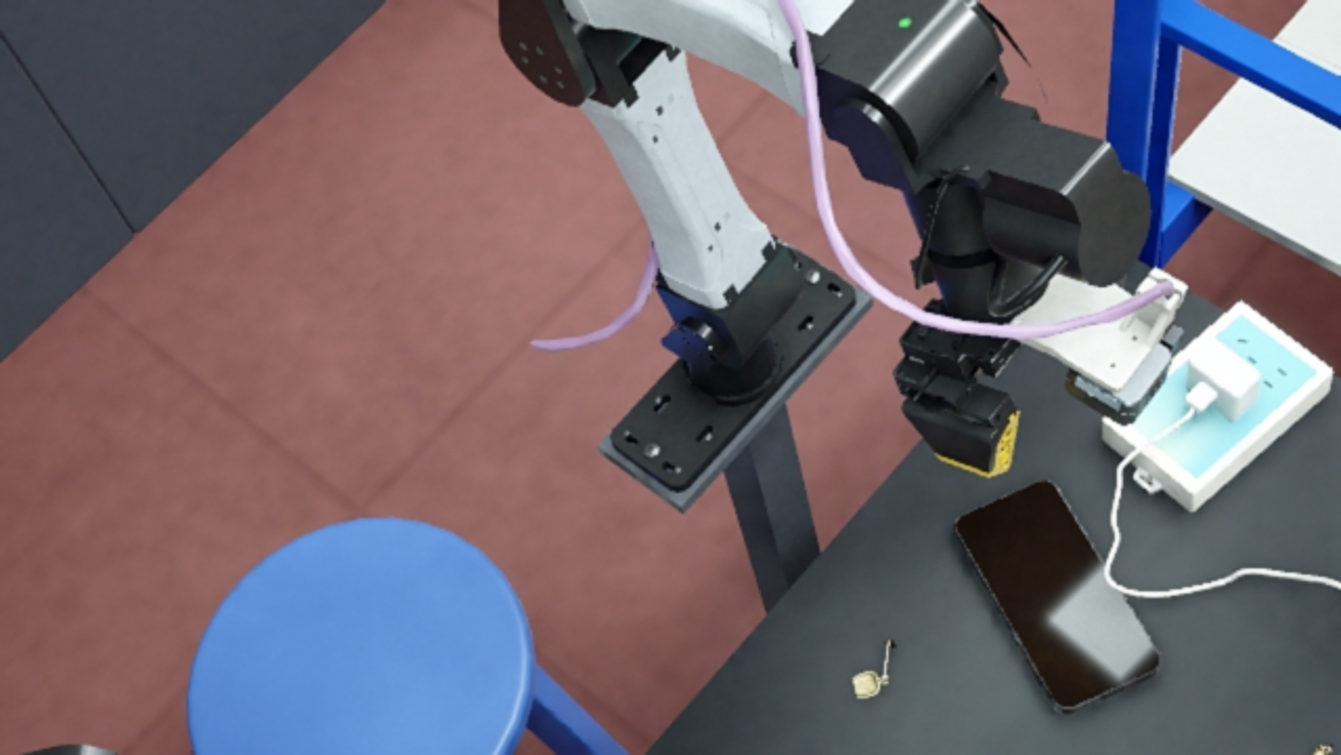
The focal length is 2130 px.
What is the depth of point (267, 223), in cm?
260.9
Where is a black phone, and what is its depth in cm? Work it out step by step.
Pixel: (1063, 628)
Edges: (1001, 497), (1114, 695)
Span in pixels = √((1114 - 1001)² + (695 - 497)²) = 228 px
Real span ≈ 15.4 cm
Distance = focal length × real span / span in pixels = 2130 × 15.4 / 228 = 143.9 cm
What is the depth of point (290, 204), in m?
2.618
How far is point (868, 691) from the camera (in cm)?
138.0
